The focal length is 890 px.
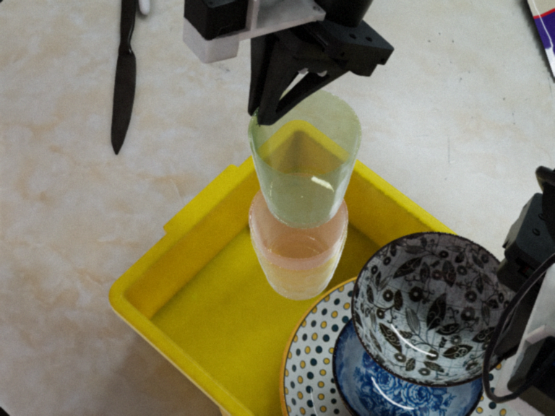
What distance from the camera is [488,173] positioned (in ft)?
2.96

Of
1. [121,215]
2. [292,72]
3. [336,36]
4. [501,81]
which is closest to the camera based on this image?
[336,36]

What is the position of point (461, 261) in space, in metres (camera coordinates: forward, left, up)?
(0.664, -0.137, -0.040)

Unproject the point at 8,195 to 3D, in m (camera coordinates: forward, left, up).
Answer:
(0.903, 0.274, 0.013)

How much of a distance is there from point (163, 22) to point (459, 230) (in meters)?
0.41

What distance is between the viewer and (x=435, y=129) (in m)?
0.93

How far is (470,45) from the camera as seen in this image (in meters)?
0.98

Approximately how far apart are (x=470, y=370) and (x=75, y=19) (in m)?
0.62

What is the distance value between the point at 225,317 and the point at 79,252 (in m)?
0.16

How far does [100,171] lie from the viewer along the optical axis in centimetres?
91.4

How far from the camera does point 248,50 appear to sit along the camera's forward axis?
3.223 feet

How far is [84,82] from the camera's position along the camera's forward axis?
967 millimetres

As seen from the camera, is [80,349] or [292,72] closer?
[292,72]

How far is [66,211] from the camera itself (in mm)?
893

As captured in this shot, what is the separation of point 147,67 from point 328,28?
0.42 metres

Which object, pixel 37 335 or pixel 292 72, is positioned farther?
pixel 37 335

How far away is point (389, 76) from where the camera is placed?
3.153 ft
